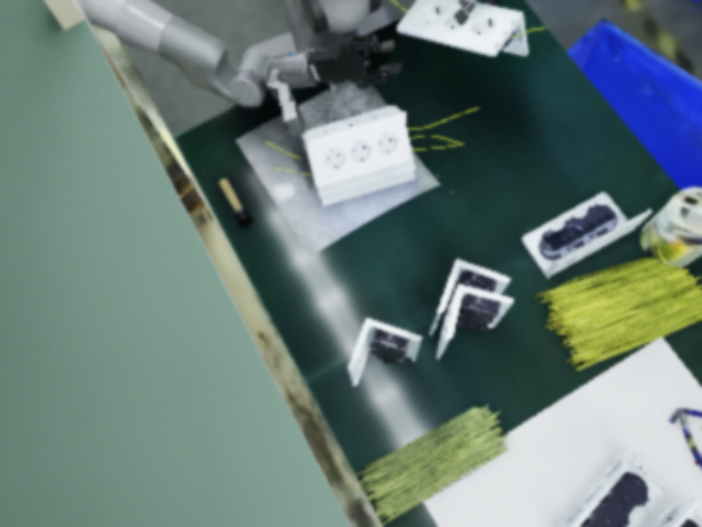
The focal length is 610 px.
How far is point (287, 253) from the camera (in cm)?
117.9
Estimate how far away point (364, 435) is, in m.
1.065
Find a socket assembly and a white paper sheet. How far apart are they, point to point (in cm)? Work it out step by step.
Socket assembly: pixel (544, 247), depth ≈ 110.0 cm
White paper sheet: pixel (627, 403), depth ≈ 102.7 cm
Gap across the image ≈ 28.8 cm
Depth gap = 110.0 - 102.7 = 7.3 cm
Distance = √(gap across the image² + depth gap²) = √(28.8² + 7.3²) = 29.7 cm
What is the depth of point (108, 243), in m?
0.630
